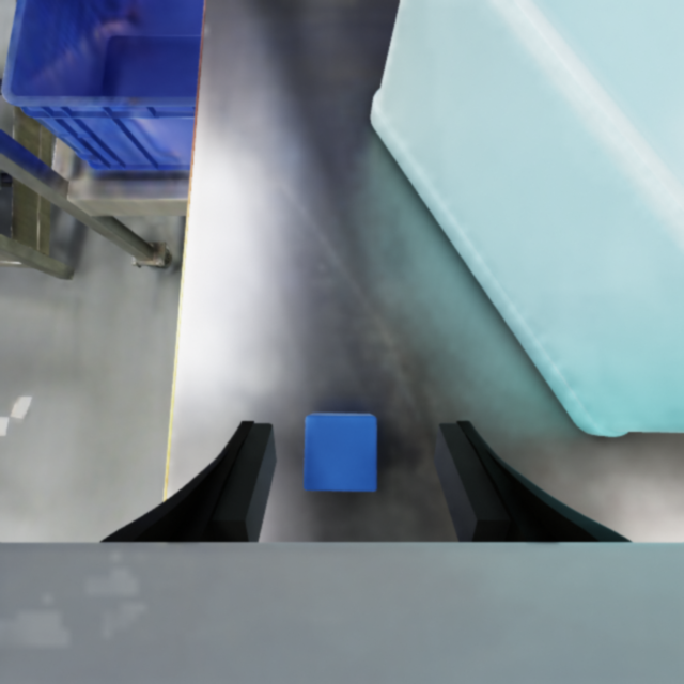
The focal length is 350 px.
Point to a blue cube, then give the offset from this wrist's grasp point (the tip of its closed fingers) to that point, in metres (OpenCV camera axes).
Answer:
(328, 450), offset (-0.012, 0.011, 0.006)

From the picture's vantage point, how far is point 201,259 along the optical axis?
8.37 inches

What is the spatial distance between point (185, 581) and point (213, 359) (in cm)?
19.4

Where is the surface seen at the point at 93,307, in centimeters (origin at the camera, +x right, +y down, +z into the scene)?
(-74.3, -10.4, 103.8)

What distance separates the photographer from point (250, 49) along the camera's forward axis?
0.235 m

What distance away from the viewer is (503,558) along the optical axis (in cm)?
2.2

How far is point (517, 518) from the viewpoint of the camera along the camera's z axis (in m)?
0.101

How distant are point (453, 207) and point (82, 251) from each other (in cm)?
124.1

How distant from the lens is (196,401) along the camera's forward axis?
0.199 meters

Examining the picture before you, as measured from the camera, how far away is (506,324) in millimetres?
204

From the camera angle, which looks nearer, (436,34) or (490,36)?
(490,36)

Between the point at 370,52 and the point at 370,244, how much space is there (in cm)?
13.6

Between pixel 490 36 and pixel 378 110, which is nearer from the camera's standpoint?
pixel 490 36

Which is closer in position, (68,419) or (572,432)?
(572,432)

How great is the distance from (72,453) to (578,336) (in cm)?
122.7

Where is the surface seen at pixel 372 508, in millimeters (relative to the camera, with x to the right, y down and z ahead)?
(17, 91, 189)

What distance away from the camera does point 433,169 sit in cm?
19.3

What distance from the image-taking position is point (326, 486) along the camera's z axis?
158 mm
